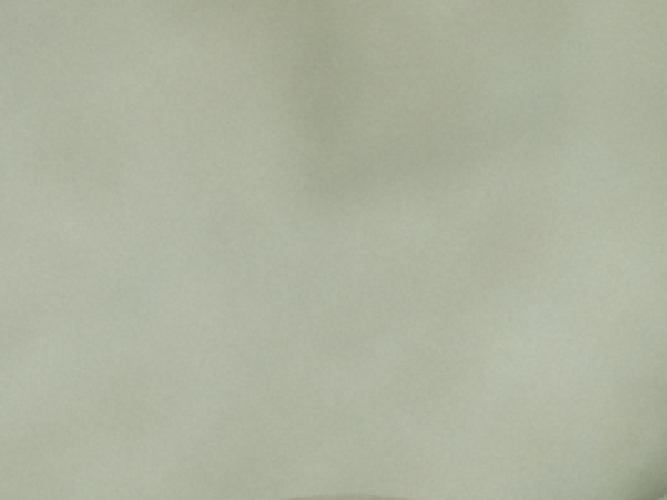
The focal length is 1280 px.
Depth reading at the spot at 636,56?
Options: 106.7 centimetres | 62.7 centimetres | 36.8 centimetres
36.8 centimetres

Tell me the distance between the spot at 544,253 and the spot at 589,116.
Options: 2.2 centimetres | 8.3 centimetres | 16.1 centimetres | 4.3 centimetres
4.3 centimetres

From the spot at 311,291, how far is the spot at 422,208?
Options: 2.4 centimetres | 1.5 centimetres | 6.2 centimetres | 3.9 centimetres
3.9 centimetres

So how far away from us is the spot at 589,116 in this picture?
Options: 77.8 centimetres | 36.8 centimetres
36.8 centimetres

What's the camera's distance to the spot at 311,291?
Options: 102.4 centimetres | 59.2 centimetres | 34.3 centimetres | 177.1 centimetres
34.3 centimetres

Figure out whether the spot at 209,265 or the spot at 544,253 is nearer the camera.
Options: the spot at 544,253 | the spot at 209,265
the spot at 209,265

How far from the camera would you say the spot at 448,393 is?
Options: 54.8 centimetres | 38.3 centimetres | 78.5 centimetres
38.3 centimetres

